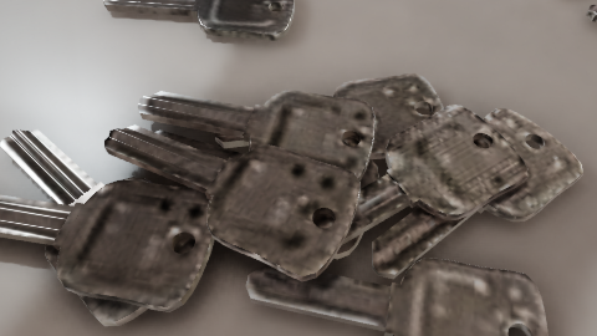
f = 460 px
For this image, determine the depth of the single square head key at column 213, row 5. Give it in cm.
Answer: ~11.5 cm
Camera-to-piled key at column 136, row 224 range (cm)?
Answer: ~7.8 cm
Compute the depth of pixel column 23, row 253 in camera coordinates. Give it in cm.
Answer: ~8.1 cm
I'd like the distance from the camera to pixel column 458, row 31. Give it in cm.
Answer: ~11.2 cm
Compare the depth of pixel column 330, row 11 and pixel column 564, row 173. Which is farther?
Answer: Pixel column 330, row 11
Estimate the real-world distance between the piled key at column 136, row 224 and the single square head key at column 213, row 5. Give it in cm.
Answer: ~6.1 cm
